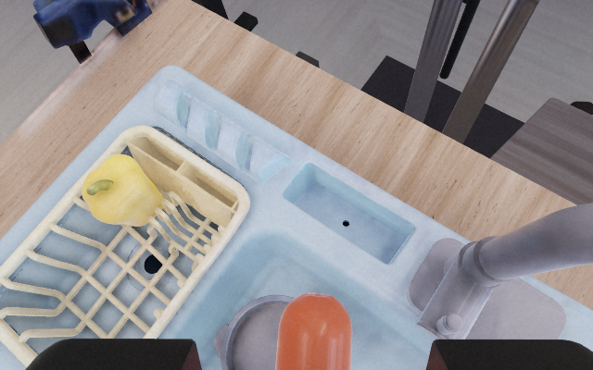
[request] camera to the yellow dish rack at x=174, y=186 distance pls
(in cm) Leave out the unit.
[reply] 32.6
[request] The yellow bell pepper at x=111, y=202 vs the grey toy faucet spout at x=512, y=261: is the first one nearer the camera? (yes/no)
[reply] No
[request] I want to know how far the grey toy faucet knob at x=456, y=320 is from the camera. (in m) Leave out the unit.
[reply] 0.176
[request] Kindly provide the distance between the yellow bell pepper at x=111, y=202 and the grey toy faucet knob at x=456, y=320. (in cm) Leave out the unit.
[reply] 23.2
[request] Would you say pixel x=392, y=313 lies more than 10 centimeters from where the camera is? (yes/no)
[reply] Yes
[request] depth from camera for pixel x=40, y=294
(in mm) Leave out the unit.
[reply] 332
